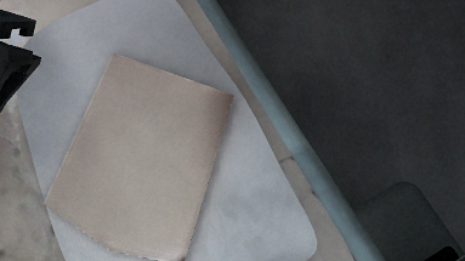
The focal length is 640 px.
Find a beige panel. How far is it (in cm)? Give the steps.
Position in the image: (174, 137)
Opposite edges: (108, 250), (170, 72)
Size in pixels = sqrt((170 - 108)^2 + (250 - 72)^2) = 188 px
Actual size: about 18.3 cm
Distance from the camera = focal length * actual size / size in pixels = 640 * 18.3 / 188 = 62.3 cm
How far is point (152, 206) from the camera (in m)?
0.582
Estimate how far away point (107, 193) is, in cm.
58.2
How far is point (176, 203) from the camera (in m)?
0.586
